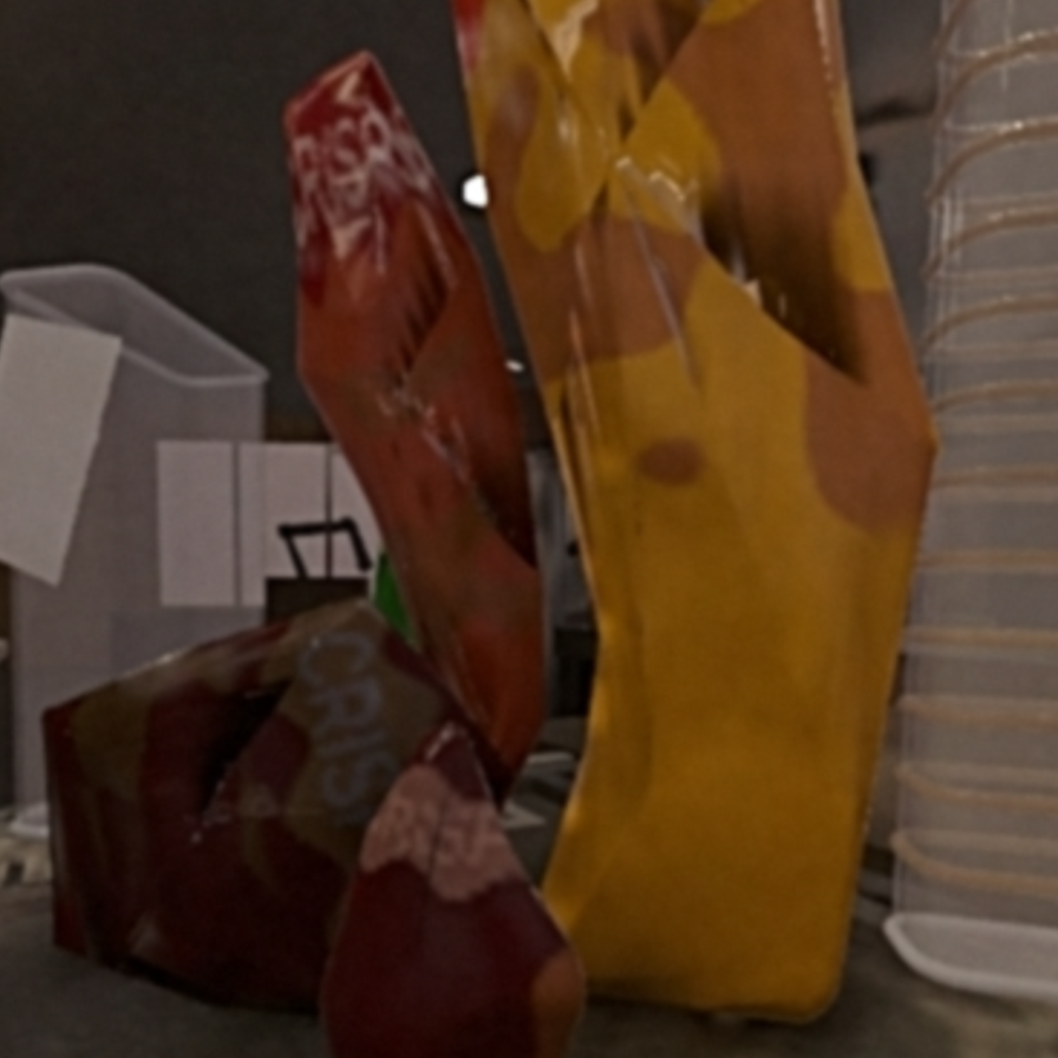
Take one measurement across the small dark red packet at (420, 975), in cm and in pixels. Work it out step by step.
Actual size ≈ 3.1 cm
Opposite edges: (331, 948), (578, 1023)
Apparent size = sqrt((578 - 331)^2 + (1023 - 948)^2) = 258 px
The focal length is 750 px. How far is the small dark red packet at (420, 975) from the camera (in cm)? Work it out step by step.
Distance = focal length * actual size / apparent size = 750 * 3.1 / 258 = 9.0 cm
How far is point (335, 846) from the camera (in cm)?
12.4
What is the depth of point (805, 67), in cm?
11.1
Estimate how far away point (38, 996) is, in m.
0.138
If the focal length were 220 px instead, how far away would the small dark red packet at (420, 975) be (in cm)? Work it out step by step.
Distance = focal length * actual size / apparent size = 220 * 3.1 / 258 = 2.6 cm
